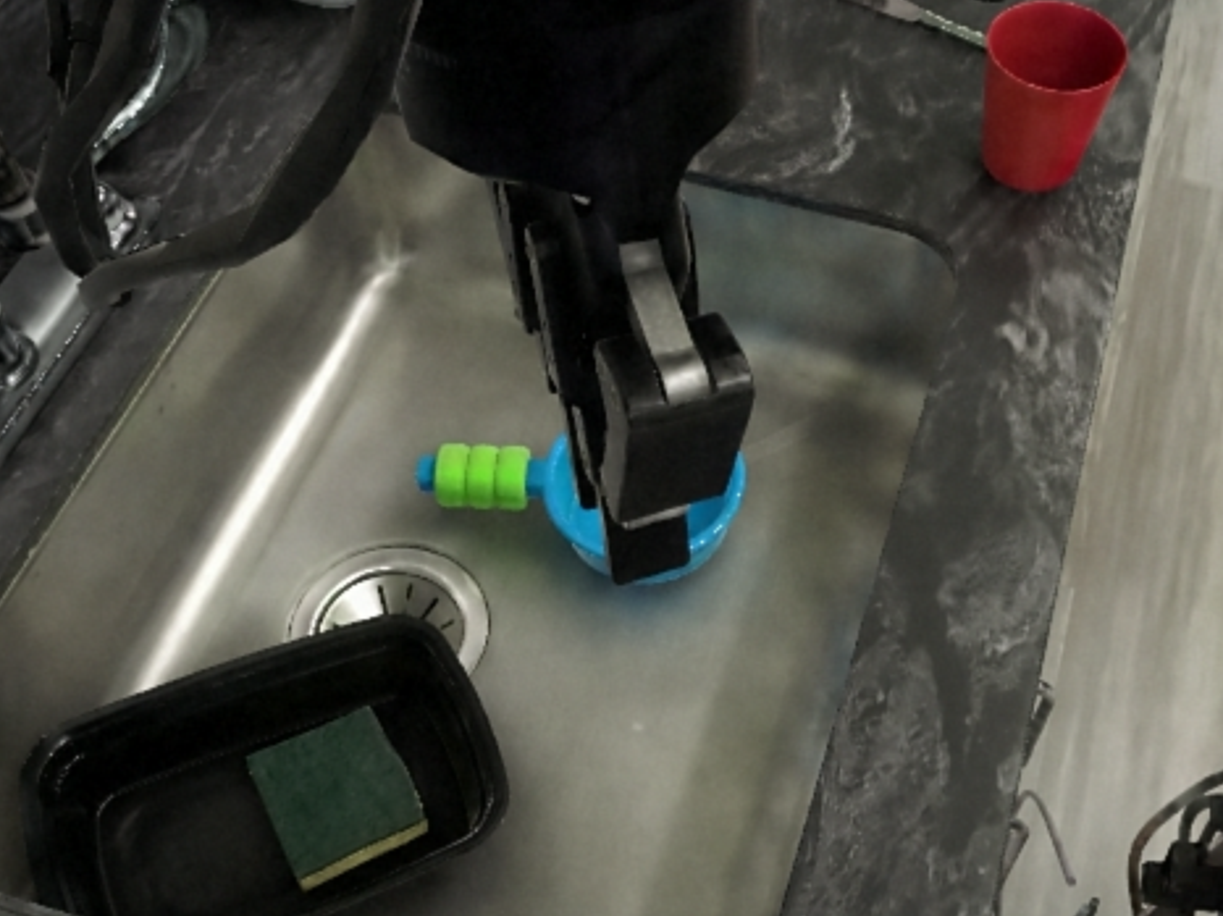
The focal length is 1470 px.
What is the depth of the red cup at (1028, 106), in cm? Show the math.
True span ~ 10.3 cm
Endpoints: (995, 178), (1077, 5)
Span in the image = sqrt((1077 - 995)**2 + (178 - 5)**2) = 191 px
Depth = focal length * true span / span in the image = 1470 * 10.3 / 191 = 79.3 cm
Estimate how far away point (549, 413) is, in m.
0.943
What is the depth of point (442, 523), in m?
0.899
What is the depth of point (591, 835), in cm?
78.8
